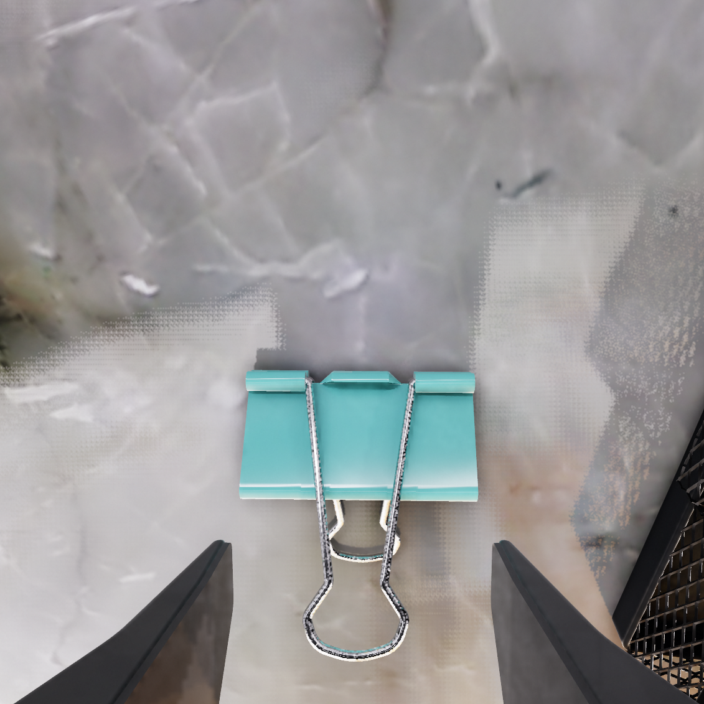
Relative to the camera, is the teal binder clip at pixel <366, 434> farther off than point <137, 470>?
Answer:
No
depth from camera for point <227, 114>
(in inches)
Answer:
Approximately 4.4 in
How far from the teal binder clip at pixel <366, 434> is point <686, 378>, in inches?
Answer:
Approximately 2.9 in
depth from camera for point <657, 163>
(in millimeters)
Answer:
Approximately 111 mm
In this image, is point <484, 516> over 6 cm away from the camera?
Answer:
Yes
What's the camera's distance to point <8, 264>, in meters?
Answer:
Approximately 0.126 m
